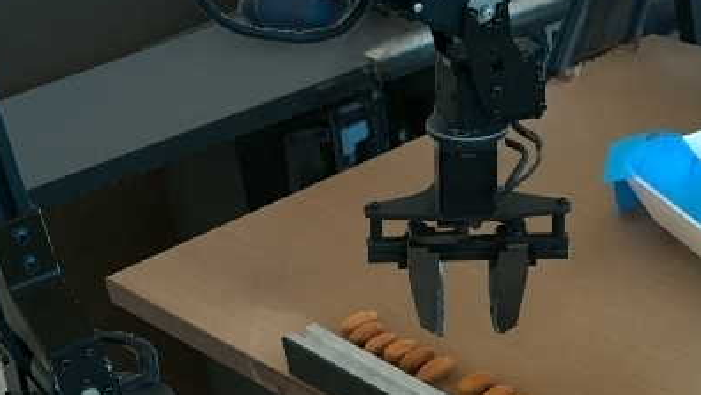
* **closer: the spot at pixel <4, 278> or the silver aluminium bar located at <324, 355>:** the spot at pixel <4, 278>
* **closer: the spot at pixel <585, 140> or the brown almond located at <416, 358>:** the brown almond located at <416, 358>
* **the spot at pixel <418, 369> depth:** 1209 mm
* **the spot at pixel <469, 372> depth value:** 1195 mm
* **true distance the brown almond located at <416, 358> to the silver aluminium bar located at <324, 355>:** 48 mm
